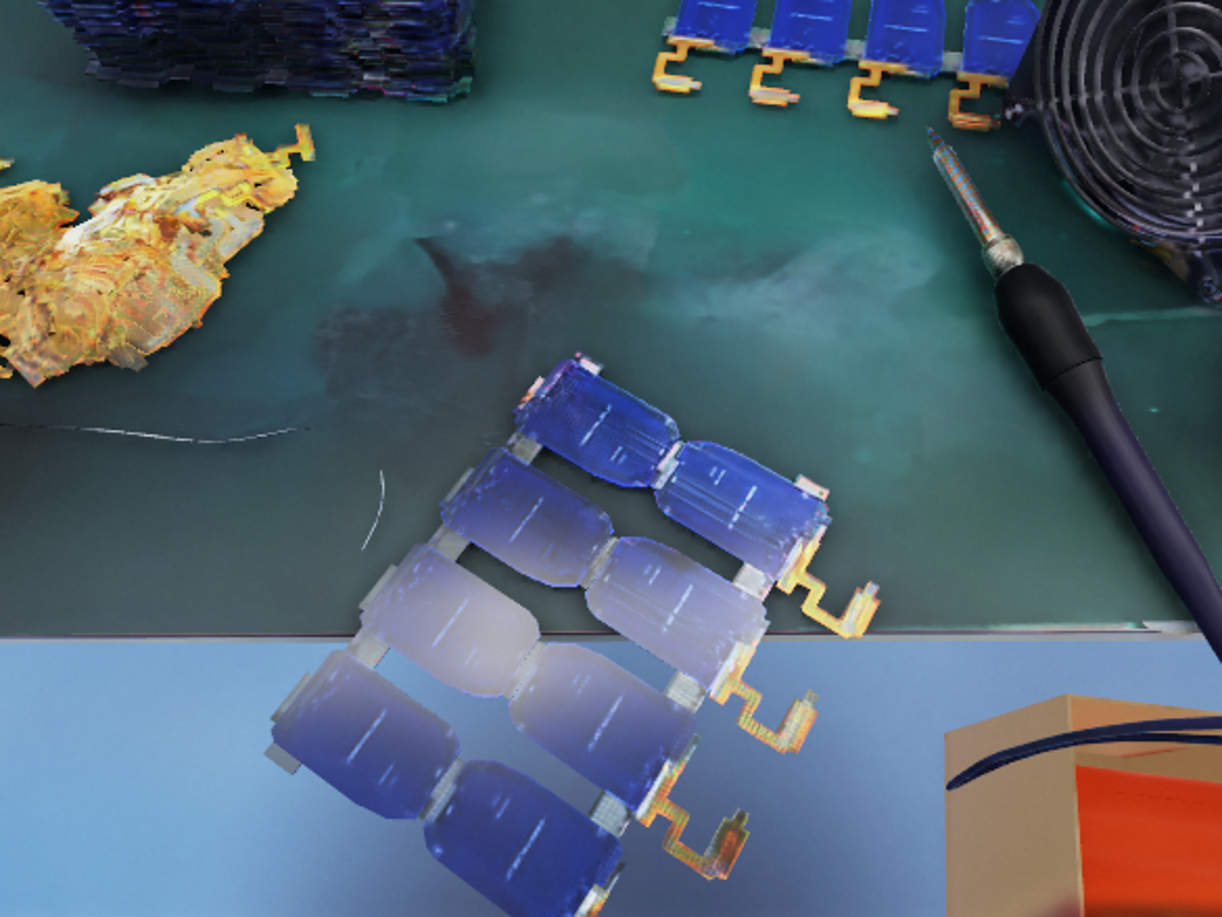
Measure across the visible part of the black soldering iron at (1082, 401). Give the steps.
True span ≈ 20.6 cm
Edges: (949, 146), (1220, 664)
Span in pixels = sqrt((1220 - 949)^2 + (664 - 146)^2) = 585 px
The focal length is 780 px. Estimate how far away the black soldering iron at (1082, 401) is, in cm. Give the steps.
Distance from the camera = focal length * true span / span in pixels = 780 * 20.6 / 585 = 27.5 cm
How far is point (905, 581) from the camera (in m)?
0.261
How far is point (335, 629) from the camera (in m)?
0.257
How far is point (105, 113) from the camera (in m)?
0.339
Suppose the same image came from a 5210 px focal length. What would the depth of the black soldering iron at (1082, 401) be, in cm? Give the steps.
Distance from the camera = focal length * true span / span in pixels = 5210 * 20.6 / 585 = 183.5 cm
